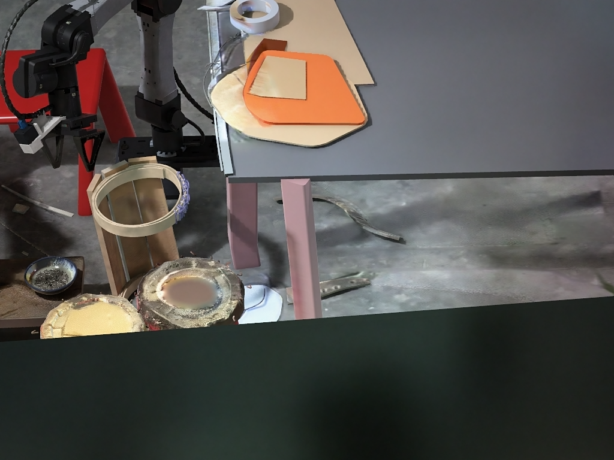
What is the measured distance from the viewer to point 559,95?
124.92 inches

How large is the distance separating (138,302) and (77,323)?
11.1cm

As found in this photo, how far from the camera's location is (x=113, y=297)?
3281mm

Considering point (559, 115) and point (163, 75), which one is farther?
point (163, 75)

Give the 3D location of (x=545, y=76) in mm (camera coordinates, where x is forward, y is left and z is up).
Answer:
(3216, -406, 261)

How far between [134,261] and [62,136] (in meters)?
0.295

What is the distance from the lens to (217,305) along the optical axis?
3249mm

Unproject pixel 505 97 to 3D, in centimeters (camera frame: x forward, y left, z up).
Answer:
(317.3, -33.4, 22.2)

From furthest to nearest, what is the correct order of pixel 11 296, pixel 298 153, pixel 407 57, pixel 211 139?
pixel 211 139 → pixel 11 296 → pixel 407 57 → pixel 298 153

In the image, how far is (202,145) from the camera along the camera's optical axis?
3.805 meters

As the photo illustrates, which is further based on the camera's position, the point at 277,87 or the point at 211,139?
the point at 211,139

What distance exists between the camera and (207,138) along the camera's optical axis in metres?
3.821

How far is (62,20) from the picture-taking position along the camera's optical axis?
337.3 centimetres

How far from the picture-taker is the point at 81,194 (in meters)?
3.812

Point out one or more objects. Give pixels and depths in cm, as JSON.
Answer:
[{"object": "beige flat sheet", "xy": [267, 84], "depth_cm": 319.7}, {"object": "flat orange panel", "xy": [320, 86], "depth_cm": 319.2}, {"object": "white tape roll", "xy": [238, 20], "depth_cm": 333.2}, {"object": "cream rounded sheet", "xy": [228, 106], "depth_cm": 316.3}]

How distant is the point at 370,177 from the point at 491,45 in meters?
0.420

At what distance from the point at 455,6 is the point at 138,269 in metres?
0.801

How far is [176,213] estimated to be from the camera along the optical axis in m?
3.409
